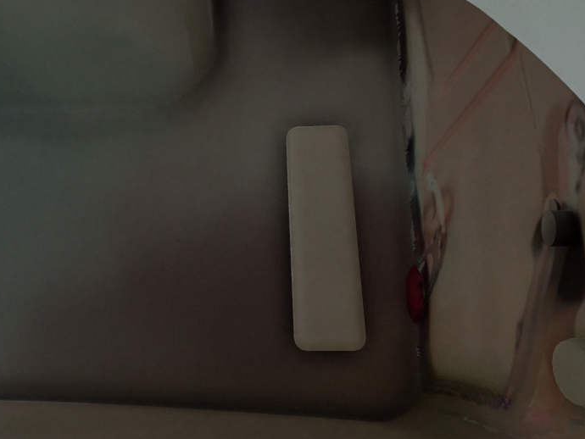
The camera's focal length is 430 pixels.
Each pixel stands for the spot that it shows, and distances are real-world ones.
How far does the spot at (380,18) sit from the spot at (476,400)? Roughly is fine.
about 14 cm
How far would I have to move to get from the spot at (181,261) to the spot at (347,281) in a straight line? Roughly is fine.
about 6 cm
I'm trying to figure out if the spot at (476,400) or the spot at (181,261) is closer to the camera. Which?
the spot at (476,400)
